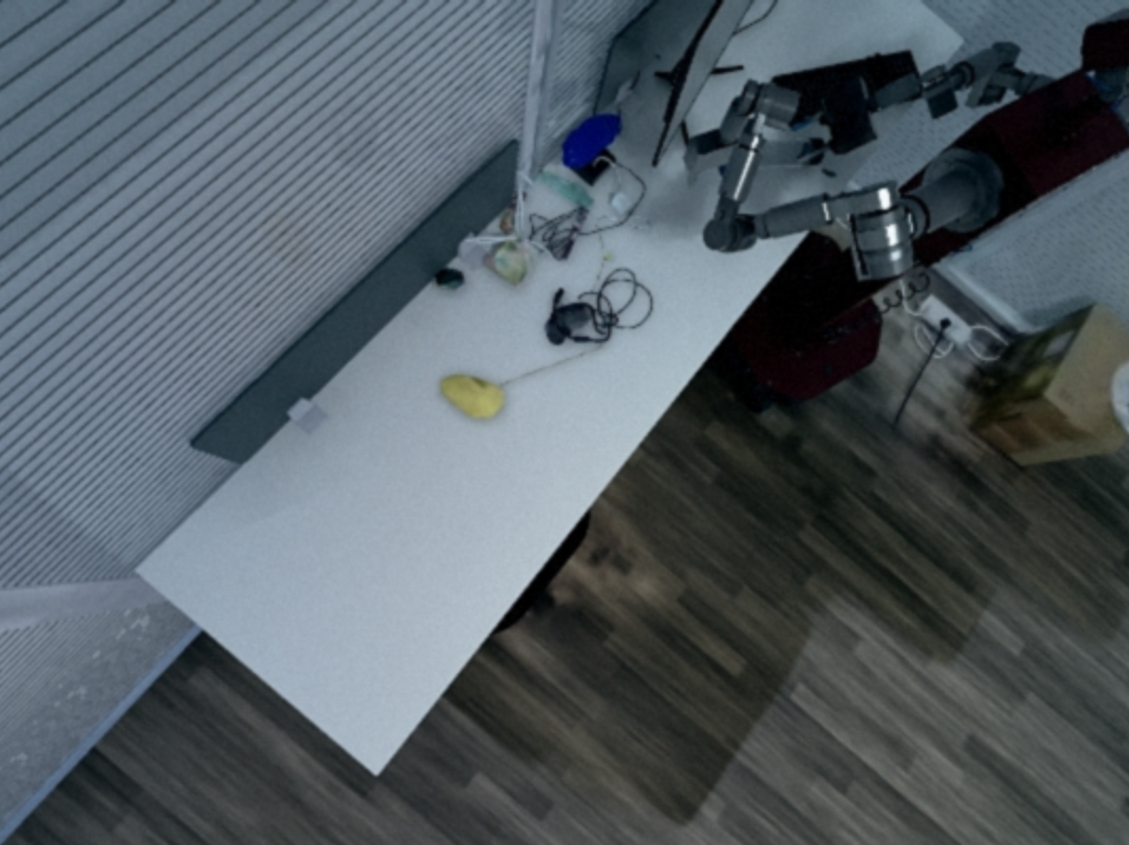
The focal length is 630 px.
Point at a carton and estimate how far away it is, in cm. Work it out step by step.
Pixel: (1072, 405)
Edge pixels: (1008, 343), (1128, 438)
Span in the image = √((1128 - 1008)² + (438 - 343)²) = 153 px
Actual span ≈ 55.0 cm
Depth = focal length · actual span / span in the image = 630 · 55.0 / 153 = 226.5 cm
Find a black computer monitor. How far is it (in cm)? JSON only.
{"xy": [687, 68], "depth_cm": 115.0}
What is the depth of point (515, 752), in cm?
193.3
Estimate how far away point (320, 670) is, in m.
1.22
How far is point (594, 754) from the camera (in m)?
1.97
